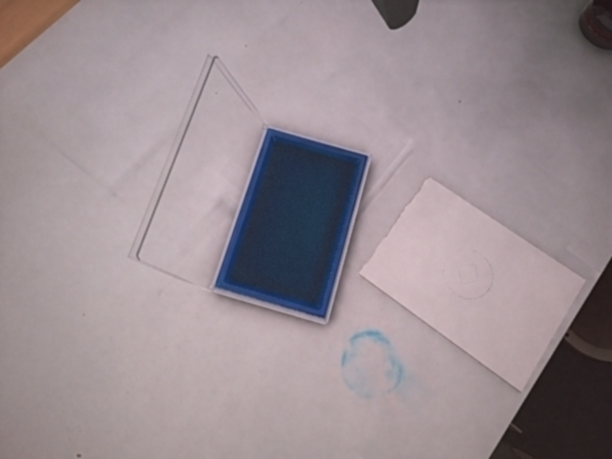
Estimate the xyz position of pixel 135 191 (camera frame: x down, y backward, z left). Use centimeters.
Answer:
(-3.0, -35.8, 13.5)

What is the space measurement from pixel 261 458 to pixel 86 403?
12.8 centimetres

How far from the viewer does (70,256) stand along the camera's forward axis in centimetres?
34.2

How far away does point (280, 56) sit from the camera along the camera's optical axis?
0.40 meters

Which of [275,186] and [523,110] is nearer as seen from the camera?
[275,186]

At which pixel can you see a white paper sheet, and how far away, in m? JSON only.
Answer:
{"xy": [507, 301], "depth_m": 0.349}

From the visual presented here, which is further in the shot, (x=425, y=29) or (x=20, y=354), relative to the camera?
(x=425, y=29)

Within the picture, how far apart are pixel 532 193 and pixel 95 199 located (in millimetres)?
354

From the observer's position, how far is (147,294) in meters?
0.34

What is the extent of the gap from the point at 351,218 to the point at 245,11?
0.22 m

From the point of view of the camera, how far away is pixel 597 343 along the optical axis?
2.167 ft

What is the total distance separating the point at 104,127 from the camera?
370 mm

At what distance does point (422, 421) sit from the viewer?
324 mm

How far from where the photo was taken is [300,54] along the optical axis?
1.304ft

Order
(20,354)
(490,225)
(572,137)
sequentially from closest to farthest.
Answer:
(20,354) < (490,225) < (572,137)

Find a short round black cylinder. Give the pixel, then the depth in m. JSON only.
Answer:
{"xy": [582, 21], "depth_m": 0.414}

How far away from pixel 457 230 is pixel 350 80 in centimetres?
15.8

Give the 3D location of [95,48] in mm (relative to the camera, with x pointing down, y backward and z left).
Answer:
(-156, -389, 181)

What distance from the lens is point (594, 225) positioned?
0.37 meters
